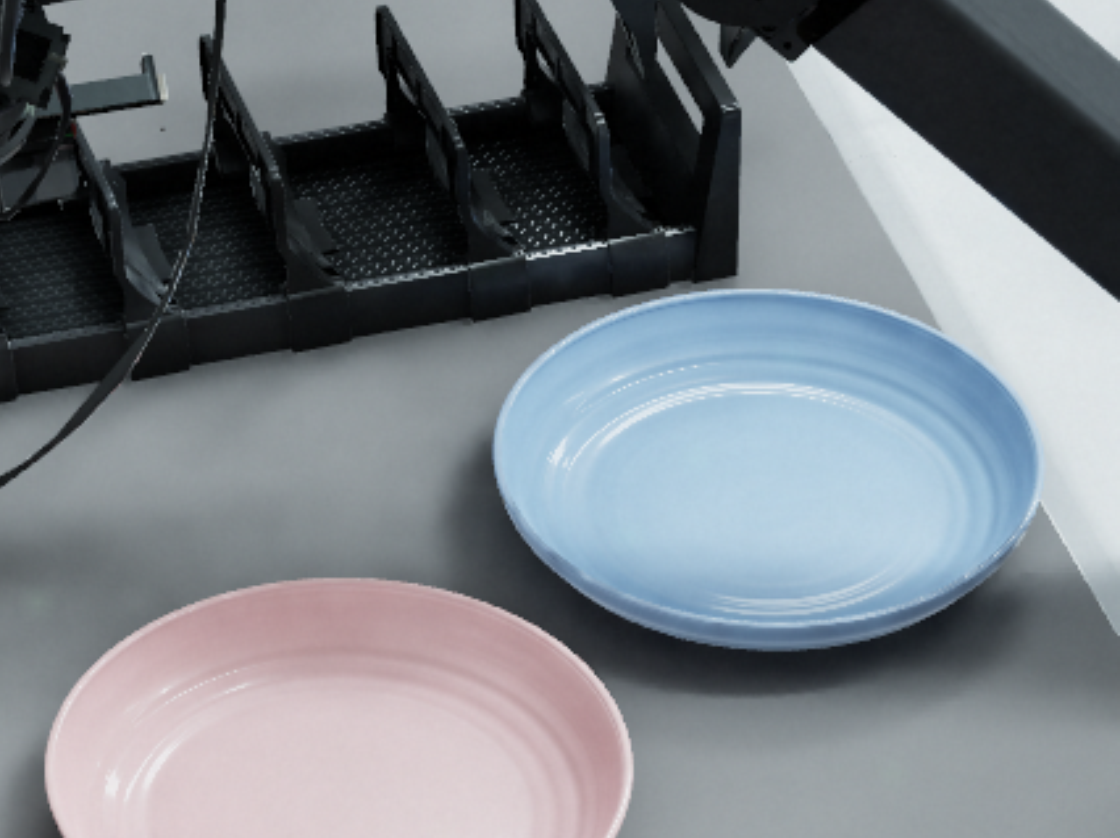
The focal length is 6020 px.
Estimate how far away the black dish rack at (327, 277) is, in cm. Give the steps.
True span ≈ 12.0 cm
Opposite edges: (395, 21), (447, 322)
Apparent span = √((447 - 395)² + (322 - 21)²) = 305 px
Distance = focal length × true span / apparent span = 6020 × 12.0 / 305 = 236.9 cm
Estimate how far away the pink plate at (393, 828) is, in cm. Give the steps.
True span ≈ 19.8 cm
Opposite edges: (45, 780), (630, 780)
Apparent span = 630 - 45 = 585 px
Distance = focal length × true span / apparent span = 6020 × 19.8 / 585 = 203.8 cm
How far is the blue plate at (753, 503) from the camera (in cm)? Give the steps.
True span ≈ 19.7 cm
Opposite edges: (494, 470), (1043, 470)
Apparent span = 1043 - 494 = 549 px
Distance = focal length × true span / apparent span = 6020 × 19.7 / 549 = 216.0 cm
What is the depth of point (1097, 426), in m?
2.213
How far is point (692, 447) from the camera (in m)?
2.207
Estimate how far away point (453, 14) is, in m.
2.446
